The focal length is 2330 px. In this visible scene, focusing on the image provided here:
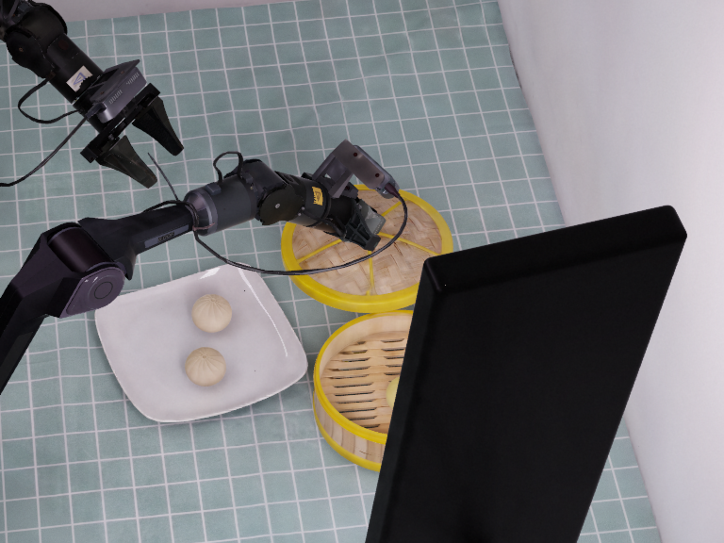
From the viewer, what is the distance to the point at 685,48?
248.5 centimetres

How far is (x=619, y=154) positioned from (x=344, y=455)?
50.1 centimetres

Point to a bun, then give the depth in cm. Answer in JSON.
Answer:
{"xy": [208, 366], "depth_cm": 292.3}

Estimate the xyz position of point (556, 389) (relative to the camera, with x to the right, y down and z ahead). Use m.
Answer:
(0.144, 0.087, 1.721)

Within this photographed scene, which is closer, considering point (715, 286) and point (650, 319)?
point (650, 319)

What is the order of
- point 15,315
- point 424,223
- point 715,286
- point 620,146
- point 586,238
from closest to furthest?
point 586,238, point 715,286, point 15,315, point 620,146, point 424,223

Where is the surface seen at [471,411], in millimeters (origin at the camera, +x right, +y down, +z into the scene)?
(80, 102, 1705)

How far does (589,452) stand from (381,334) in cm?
117.6

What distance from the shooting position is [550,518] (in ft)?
6.227

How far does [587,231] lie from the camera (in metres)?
1.597

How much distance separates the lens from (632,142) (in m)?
2.758

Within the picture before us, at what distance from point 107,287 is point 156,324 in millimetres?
379

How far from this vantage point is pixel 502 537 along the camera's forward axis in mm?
1897

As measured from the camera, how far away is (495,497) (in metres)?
1.832

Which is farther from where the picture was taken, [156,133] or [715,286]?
[156,133]

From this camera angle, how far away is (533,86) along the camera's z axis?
3.295 meters

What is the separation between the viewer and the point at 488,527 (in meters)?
1.872

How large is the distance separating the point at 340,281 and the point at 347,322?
55mm
